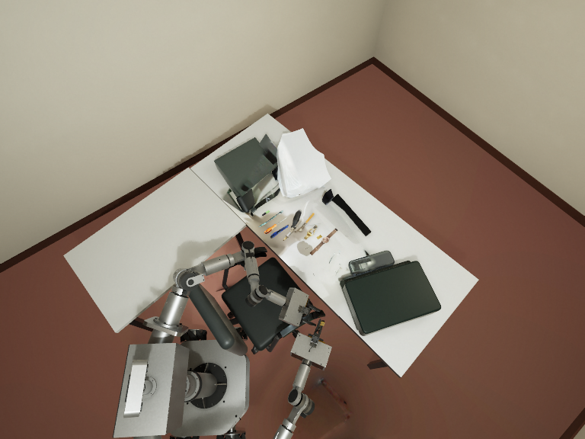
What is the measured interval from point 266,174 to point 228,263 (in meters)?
0.739

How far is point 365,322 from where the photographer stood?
1.556 m

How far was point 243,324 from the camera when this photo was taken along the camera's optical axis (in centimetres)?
198.0

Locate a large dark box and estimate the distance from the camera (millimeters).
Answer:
(404, 303), 1594 millimeters

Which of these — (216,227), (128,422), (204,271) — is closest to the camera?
(128,422)

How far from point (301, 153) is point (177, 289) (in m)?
1.144

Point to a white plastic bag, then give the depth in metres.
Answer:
(304, 165), 1.983 metres

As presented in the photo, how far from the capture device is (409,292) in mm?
1619

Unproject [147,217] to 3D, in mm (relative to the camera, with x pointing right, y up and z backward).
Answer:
(-900, 12, -1987)

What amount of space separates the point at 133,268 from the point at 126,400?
0.996m

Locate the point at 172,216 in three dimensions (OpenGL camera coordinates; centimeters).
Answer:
(-74.5, 2.1, -198.9)

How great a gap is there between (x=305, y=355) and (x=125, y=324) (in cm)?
105.5

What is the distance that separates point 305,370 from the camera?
1.186 metres

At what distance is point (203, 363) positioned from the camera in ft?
6.609

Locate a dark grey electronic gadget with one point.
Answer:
(367, 261)

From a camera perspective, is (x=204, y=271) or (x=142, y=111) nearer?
(x=204, y=271)

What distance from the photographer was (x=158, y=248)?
6.213 ft

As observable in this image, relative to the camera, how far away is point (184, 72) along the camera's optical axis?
2.362 m

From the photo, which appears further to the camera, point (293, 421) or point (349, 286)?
point (349, 286)

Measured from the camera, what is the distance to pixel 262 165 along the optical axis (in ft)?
6.709
